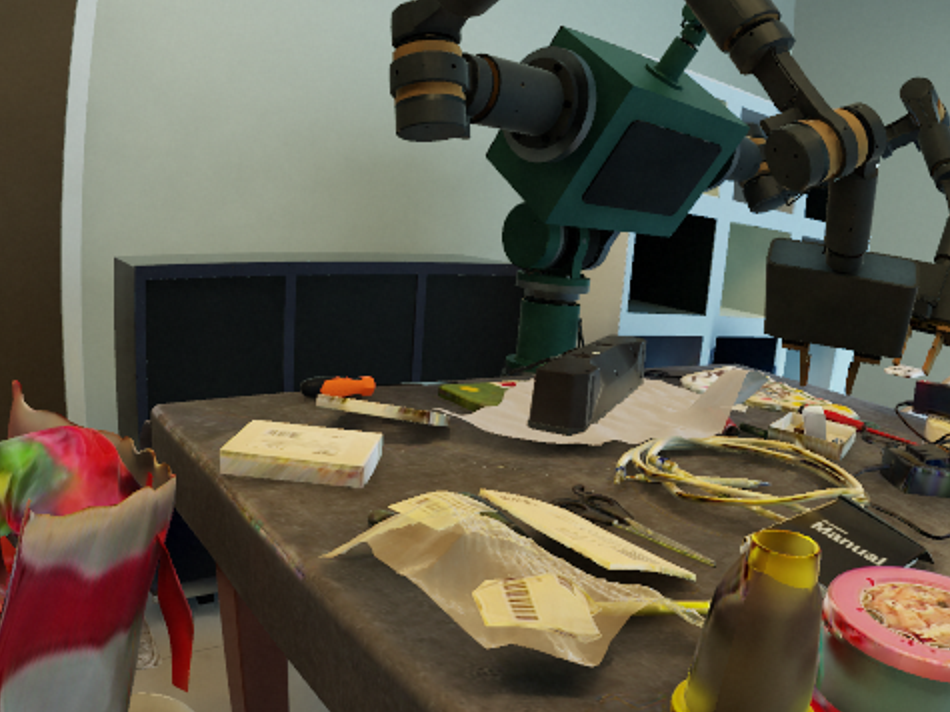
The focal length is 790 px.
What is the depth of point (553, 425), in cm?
70.4
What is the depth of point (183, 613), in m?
0.46
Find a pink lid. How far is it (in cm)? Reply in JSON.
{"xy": [905, 615], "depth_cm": 34.2}
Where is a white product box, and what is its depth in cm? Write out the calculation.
Pixel: (259, 447)
Edges: (224, 445), (377, 461)
Size in the image = sqrt((377 - 224)^2 + (461 - 445)^2) = 154 px
Physical size ≈ 11.8 cm
Distance = focal length * physical size / size in the image = 790 * 11.8 / 154 = 60.5 cm
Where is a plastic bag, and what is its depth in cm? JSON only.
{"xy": [511, 581], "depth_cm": 36.4}
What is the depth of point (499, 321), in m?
2.01
